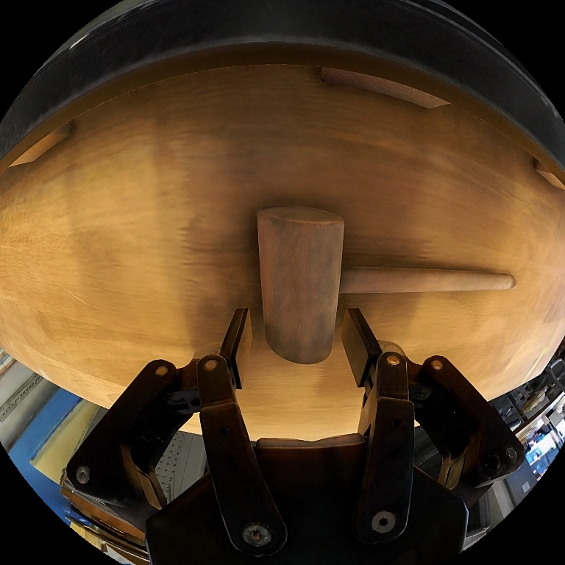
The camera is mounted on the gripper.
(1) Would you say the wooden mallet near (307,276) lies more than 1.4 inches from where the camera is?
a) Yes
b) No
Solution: a
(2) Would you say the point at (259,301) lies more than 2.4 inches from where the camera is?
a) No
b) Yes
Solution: b
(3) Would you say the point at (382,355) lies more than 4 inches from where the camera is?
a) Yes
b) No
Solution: b
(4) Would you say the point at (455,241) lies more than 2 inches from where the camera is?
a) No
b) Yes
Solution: b
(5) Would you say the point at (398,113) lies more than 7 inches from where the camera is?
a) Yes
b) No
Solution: b
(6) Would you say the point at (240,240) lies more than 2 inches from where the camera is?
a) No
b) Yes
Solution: b
